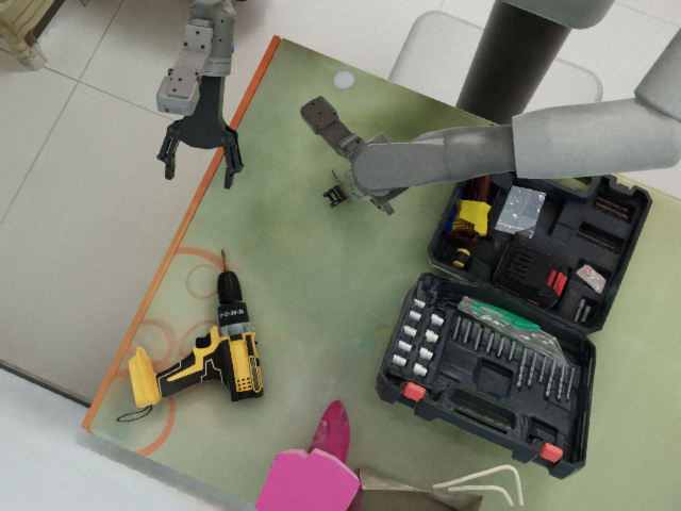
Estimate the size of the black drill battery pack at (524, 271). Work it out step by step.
Physical span ≈ 10.2 cm
Edge pixels: (500, 261), (562, 288)
Span in the image = √((562 − 500)² + (288 − 261)²) = 68 px
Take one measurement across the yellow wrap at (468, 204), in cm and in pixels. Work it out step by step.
Physical span ≈ 5.4 cm
Edge pixels: (456, 201), (489, 211)
Span in the image = √((489 − 456)² + (211 − 201)²) = 34 px
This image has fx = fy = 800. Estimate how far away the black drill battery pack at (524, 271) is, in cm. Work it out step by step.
Distance from the camera = focal length × physical span / span in the image = 800 × 10.2 / 68 = 120.0 cm
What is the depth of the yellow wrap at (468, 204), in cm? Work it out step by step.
Distance from the camera = focal length × physical span / span in the image = 800 × 5.4 / 34 = 127.1 cm
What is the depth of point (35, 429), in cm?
119.2
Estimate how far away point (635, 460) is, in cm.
121.3
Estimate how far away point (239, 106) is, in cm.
132.7
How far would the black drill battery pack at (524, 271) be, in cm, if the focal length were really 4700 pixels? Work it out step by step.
Distance from the camera = focal length × physical span / span in the image = 4700 × 10.2 / 68 = 705.0 cm
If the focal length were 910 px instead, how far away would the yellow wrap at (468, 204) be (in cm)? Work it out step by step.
Distance from the camera = focal length × physical span / span in the image = 910 × 5.4 / 34 = 144.5 cm
